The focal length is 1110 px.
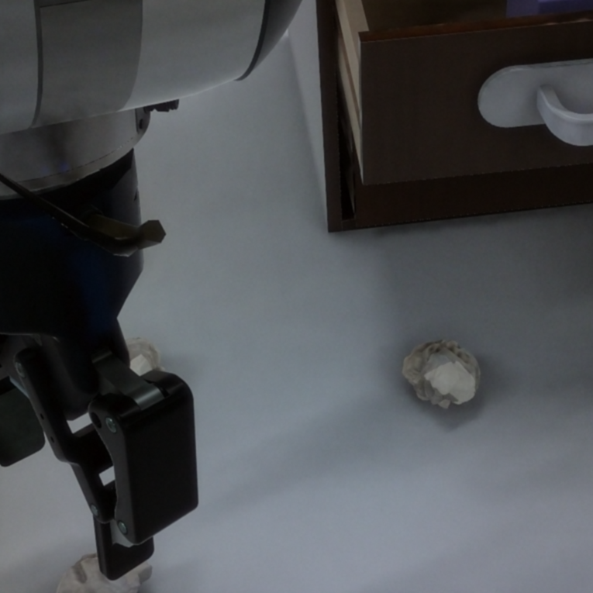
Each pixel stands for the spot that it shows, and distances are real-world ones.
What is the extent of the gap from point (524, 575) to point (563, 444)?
0.082 meters

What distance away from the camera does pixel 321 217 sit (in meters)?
0.709

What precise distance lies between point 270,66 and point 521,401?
0.385 meters

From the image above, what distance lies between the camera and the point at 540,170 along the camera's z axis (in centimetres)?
66.7

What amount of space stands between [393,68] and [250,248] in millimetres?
220

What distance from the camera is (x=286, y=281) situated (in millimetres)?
664

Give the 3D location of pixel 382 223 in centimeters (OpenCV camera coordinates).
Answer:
(5.3, -4.5, 68.2)

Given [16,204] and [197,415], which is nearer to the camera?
[16,204]

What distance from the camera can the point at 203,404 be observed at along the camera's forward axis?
593 mm

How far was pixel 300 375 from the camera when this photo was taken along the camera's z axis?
60.5 centimetres

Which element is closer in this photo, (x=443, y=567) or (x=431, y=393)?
(x=443, y=567)

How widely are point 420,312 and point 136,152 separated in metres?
0.256

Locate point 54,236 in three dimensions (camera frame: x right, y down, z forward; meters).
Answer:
(-0.073, -0.018, 0.335)

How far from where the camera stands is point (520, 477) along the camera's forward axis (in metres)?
0.544

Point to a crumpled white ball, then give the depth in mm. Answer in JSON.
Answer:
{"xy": [439, 379], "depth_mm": 560}

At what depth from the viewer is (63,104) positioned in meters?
0.216

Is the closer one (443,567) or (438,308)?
(443,567)

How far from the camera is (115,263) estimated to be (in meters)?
0.358
